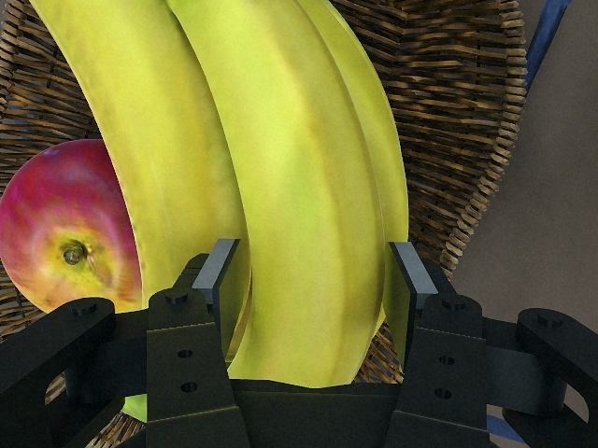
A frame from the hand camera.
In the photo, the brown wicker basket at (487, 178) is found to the right of the gripper.
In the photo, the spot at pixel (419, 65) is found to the right of the gripper.
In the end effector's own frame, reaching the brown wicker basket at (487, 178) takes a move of 69 mm right, 16 mm up and 60 mm forward.
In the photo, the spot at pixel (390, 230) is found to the right of the gripper.
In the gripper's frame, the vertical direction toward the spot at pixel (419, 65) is up.
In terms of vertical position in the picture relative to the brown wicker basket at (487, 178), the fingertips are further down.
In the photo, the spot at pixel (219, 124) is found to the left of the gripper.
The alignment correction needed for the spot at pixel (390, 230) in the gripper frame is 24 mm right and 11 mm up.
